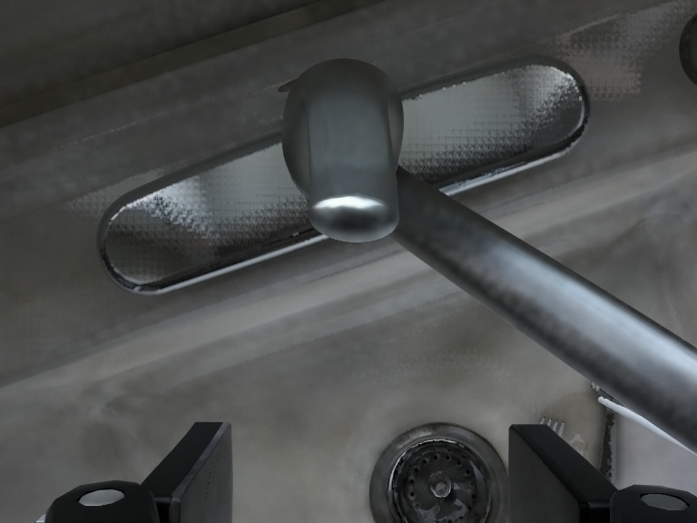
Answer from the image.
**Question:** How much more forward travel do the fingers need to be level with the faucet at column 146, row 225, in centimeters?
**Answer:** approx. 19.5 centimeters

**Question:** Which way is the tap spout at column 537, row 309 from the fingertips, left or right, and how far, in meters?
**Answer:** right by 0.061 meters

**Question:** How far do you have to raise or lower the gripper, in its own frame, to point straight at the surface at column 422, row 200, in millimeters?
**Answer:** up by 59 millimeters

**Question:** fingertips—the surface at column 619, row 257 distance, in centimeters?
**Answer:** approx. 44.4 centimeters

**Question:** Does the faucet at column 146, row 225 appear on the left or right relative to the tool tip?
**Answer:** left

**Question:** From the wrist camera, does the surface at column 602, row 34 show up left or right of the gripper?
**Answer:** right

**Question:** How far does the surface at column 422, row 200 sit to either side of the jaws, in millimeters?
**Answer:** right by 26 millimeters

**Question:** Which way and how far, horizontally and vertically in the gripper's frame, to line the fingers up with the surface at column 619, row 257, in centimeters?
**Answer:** right by 21.1 centimeters and up by 2.7 centimeters

